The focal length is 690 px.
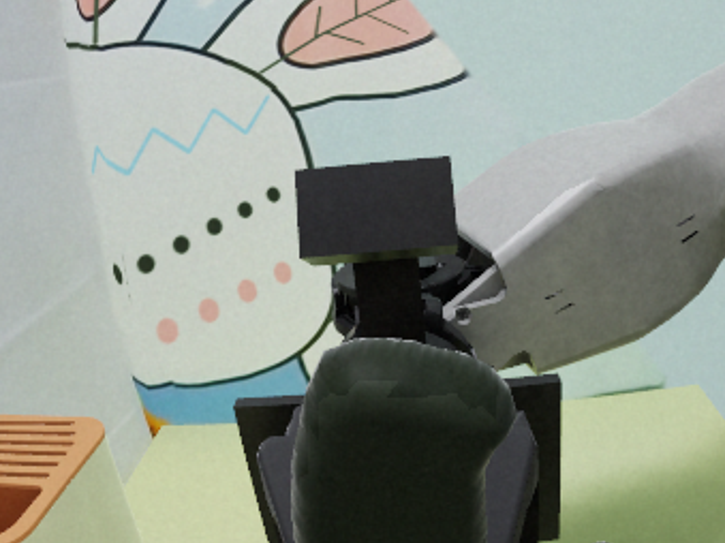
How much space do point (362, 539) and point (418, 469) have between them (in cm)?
1.7

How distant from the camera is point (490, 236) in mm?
298

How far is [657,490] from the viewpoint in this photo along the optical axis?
560 millimetres

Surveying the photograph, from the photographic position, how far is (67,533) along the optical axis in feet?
1.100

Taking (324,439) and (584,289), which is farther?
(584,289)

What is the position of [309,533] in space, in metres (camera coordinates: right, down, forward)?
(-0.009, 0.042, 0.107)

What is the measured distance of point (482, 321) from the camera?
11.46 inches

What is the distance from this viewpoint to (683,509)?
52.7 centimetres

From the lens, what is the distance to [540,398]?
0.205 metres

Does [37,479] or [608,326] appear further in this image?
[37,479]

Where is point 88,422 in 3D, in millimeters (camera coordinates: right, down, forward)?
(-173, 94, 405)

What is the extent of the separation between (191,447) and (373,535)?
0.679 metres

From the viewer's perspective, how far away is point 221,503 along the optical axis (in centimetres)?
63.4

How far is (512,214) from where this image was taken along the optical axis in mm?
301

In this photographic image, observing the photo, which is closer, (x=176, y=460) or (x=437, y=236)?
(x=437, y=236)

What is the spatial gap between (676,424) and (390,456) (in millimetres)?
654

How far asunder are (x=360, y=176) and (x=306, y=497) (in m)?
0.099
